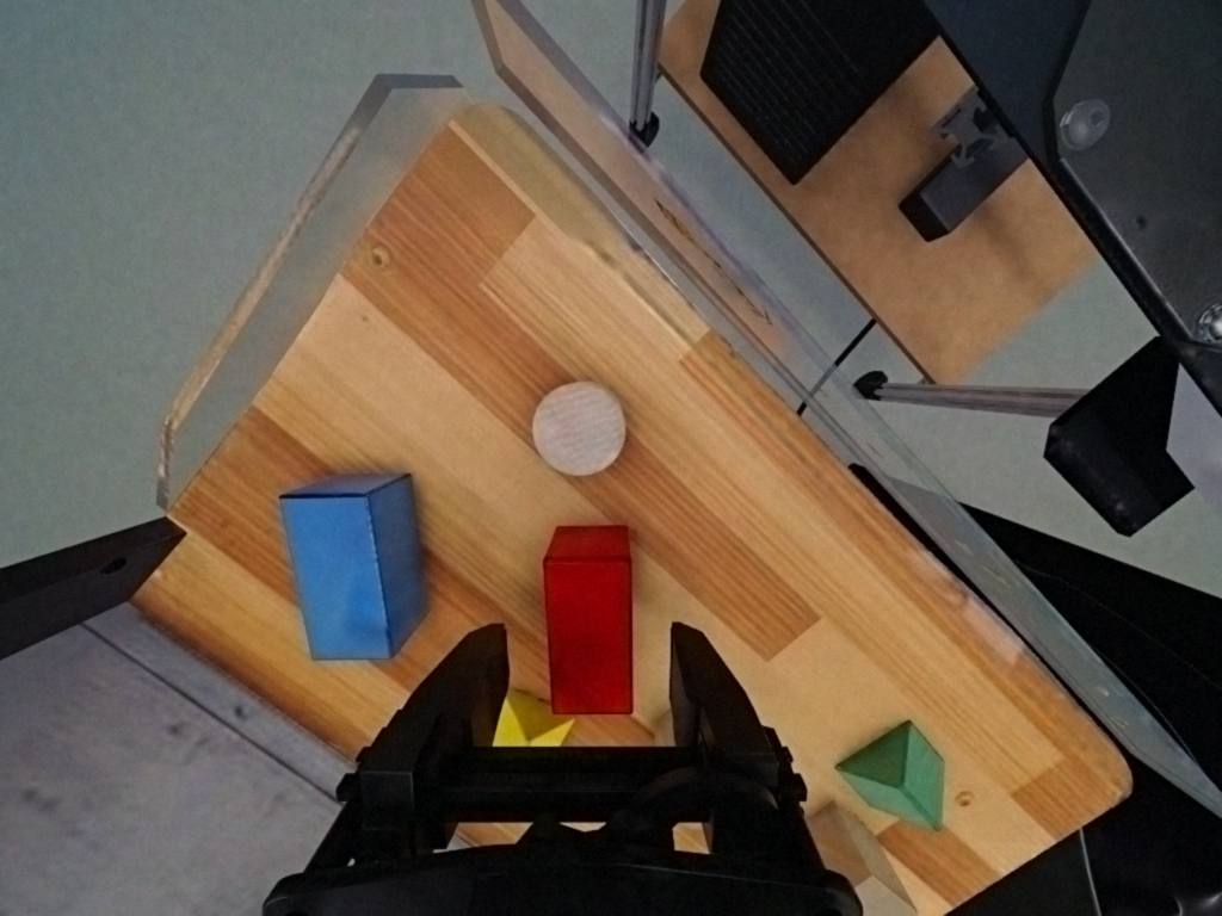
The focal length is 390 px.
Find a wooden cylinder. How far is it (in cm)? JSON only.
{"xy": [582, 431], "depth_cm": 11.8}
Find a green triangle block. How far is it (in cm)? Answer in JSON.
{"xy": [901, 762], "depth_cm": 16.2}
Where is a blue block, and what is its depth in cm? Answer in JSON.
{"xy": [369, 568], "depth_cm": 12.9}
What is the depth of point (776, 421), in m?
0.146
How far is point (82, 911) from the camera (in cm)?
11.0
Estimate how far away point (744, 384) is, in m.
0.144
